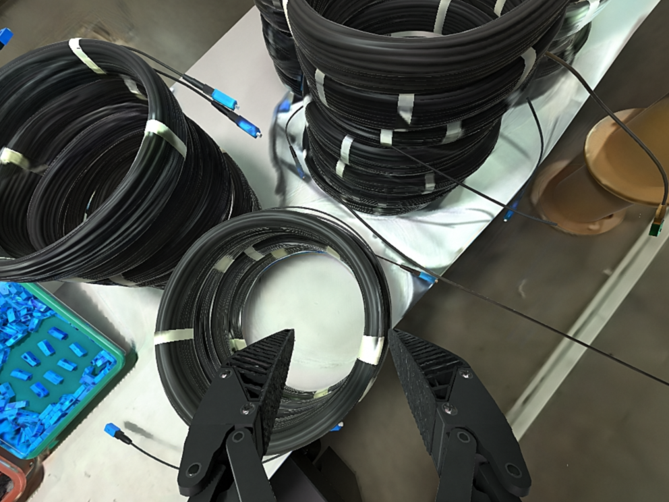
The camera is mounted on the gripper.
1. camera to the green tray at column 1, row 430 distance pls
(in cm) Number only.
41.4
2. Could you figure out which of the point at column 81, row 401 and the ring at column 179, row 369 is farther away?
point at column 81, row 401
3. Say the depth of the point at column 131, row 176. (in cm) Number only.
21.7
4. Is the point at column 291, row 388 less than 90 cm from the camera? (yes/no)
Yes
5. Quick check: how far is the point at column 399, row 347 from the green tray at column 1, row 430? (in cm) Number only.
68.2
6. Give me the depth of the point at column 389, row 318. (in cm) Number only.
29.1
